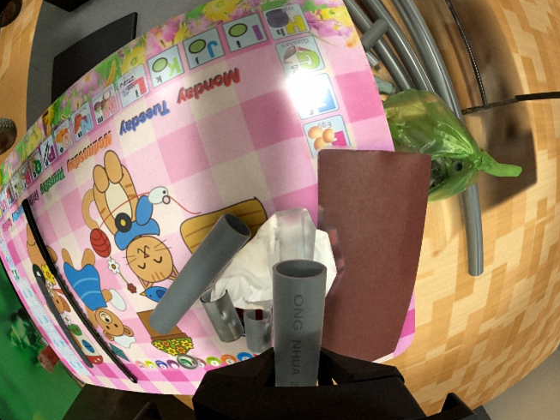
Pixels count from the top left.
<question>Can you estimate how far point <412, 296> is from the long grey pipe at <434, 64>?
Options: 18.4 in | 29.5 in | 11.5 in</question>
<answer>18.4 in</answer>
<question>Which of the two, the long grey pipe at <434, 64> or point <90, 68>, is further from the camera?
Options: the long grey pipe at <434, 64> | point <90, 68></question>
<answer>the long grey pipe at <434, 64></answer>
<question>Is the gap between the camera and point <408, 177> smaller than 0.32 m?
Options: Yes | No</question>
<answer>Yes</answer>
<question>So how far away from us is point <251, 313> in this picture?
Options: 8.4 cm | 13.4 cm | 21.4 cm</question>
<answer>21.4 cm</answer>
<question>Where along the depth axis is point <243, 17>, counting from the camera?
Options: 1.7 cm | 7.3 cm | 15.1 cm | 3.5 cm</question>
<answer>15.1 cm</answer>
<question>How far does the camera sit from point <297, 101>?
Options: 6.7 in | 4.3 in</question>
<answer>6.7 in</answer>
